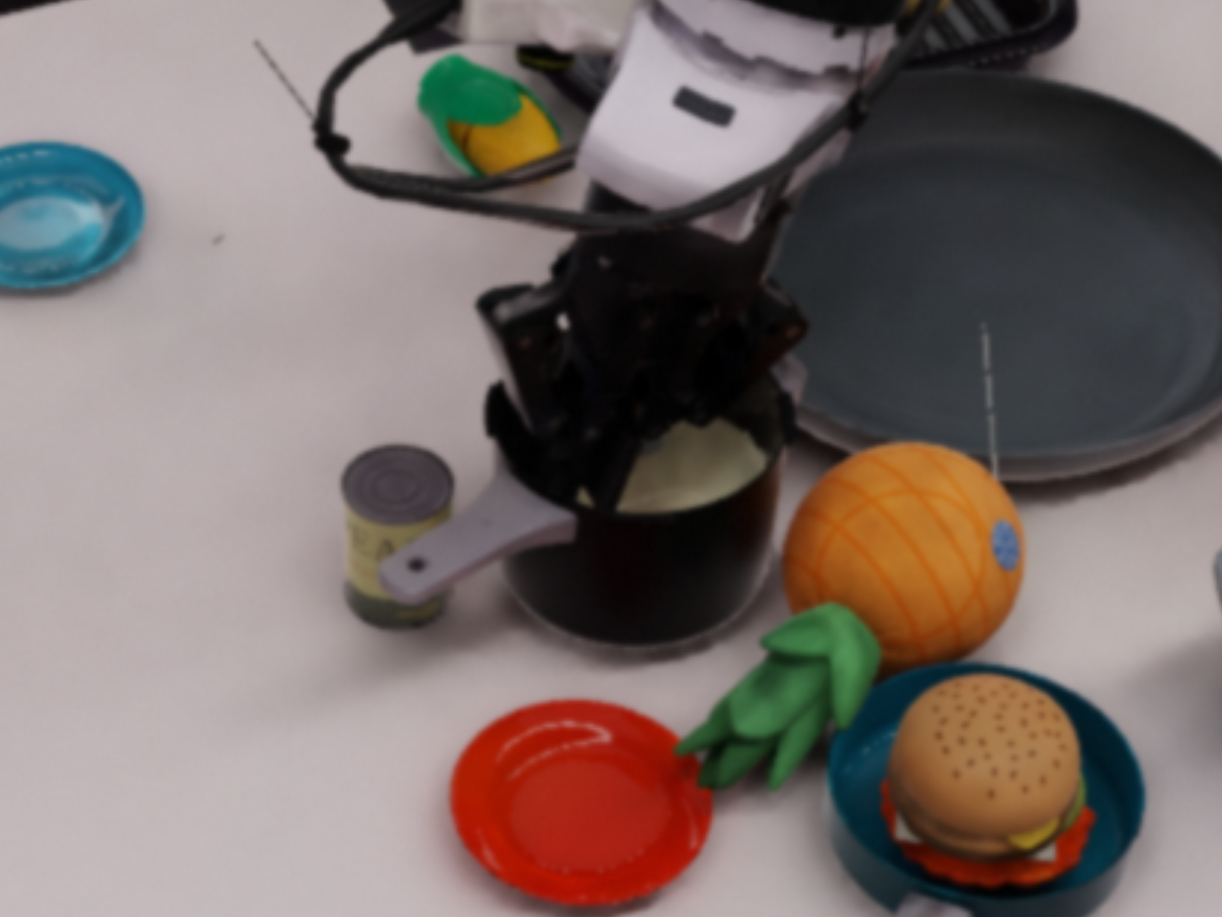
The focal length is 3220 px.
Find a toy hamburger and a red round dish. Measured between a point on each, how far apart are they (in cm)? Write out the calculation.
Toy hamburger: at (953, 787), depth ≈ 112.7 cm
Red round dish: at (582, 802), depth ≈ 120.6 cm
Gap in the image plane ≈ 12.0 cm
Depth gap = 120.6 - 112.7 = 7.9 cm
Distance = √(gap in the image plane² + depth gap²) = √(12.0² + 7.9²) = 14.4 cm
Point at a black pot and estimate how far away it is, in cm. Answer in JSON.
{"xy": [704, 589], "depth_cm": 122.5}
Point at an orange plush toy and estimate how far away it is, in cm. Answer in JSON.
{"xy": [903, 589], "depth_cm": 118.8}
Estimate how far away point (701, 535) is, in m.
1.20
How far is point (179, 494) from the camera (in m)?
1.34
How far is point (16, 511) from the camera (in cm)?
133.9
